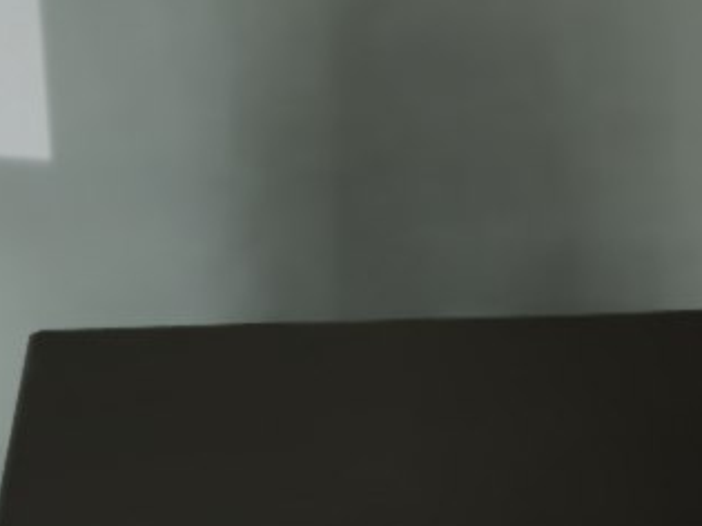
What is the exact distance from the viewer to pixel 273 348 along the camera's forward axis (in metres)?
0.096

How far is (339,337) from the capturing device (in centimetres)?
9.6

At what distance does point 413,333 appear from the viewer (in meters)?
0.096

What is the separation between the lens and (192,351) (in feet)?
0.317

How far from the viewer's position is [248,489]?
90 mm

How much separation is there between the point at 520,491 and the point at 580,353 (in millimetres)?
11

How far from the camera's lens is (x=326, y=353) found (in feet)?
0.314

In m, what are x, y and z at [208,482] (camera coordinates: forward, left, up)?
(0.091, 0.009, -0.014)

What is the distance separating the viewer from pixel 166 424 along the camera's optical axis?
0.094 metres

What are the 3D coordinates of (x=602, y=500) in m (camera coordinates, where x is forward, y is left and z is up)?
(0.088, -0.016, -0.015)

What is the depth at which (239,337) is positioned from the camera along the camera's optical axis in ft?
0.318

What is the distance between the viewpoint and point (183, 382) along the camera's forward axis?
95 millimetres

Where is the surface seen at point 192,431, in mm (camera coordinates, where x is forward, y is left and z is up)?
(93, 10, -11)

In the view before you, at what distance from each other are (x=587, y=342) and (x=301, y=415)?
20mm

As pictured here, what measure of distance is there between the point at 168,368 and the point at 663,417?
3.3cm
